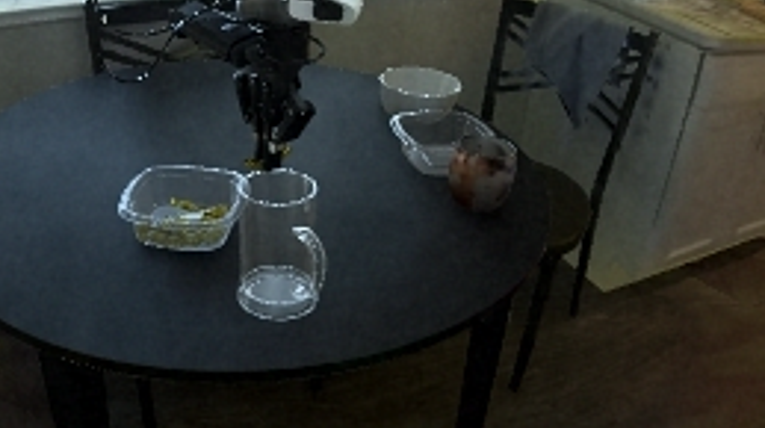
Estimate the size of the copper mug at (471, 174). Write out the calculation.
Physical span ≈ 9.8 cm
Edge pixels: (448, 174), (513, 174)
Span in the image = 513 - 448 = 65 px
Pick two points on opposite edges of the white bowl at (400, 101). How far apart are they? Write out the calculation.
Physical span ≈ 14.7 cm
Edge pixels: (381, 92), (460, 92)
Span in the image = 460 - 381 = 79 px
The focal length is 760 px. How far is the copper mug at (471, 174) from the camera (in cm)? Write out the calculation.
Depth = focal length · physical span / span in the image = 760 · 9.8 / 65 = 114.6 cm
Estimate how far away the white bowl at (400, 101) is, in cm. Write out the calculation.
Depth = focal length · physical span / span in the image = 760 · 14.7 / 79 = 141.4 cm
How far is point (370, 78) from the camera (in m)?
1.675
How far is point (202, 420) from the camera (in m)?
1.724
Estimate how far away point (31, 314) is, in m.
0.868
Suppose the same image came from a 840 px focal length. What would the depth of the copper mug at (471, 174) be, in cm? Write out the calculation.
Depth = focal length · physical span / span in the image = 840 · 9.8 / 65 = 126.6 cm
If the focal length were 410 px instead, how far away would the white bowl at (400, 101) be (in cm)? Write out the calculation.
Depth = focal length · physical span / span in the image = 410 · 14.7 / 79 = 76.3 cm
